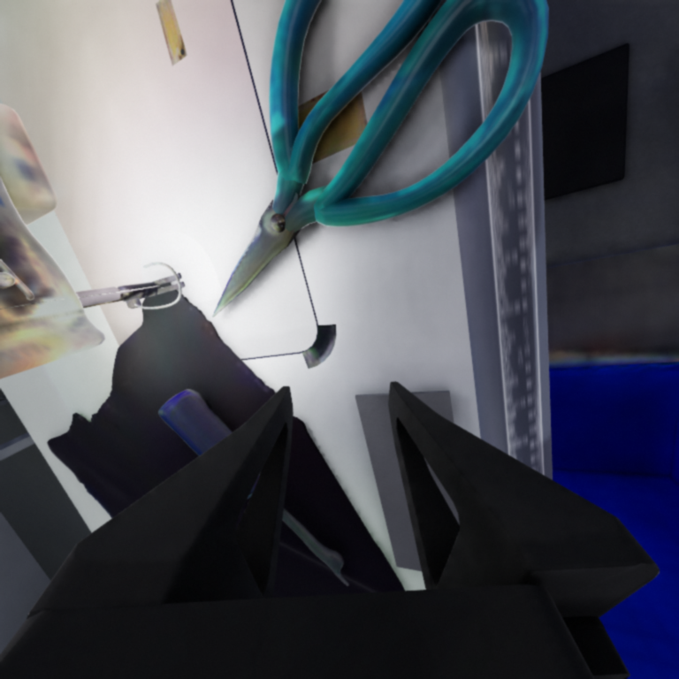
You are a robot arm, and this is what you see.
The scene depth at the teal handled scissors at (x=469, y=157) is 9.9 cm.
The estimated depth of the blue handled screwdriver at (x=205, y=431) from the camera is 17.8 cm.
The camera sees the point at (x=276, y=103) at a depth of 11.5 cm.
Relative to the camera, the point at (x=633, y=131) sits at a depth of 46.1 cm.
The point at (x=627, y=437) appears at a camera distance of 77.5 cm.
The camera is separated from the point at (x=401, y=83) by 9.9 cm.
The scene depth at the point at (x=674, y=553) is 60.4 cm.
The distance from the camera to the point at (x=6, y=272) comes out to 8.2 cm.
